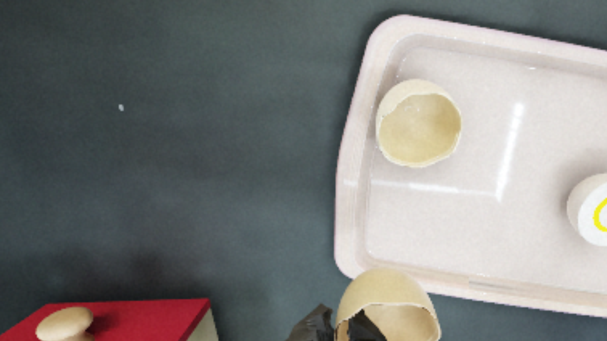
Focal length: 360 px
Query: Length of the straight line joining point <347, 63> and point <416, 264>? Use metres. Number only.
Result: 0.127
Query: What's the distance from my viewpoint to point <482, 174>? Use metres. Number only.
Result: 0.192
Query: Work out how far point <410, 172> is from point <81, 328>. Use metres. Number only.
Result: 0.196
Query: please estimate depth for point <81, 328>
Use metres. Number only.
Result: 0.209
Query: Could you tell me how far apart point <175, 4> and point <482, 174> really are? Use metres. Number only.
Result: 0.181
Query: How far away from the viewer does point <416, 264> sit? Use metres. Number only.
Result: 0.216
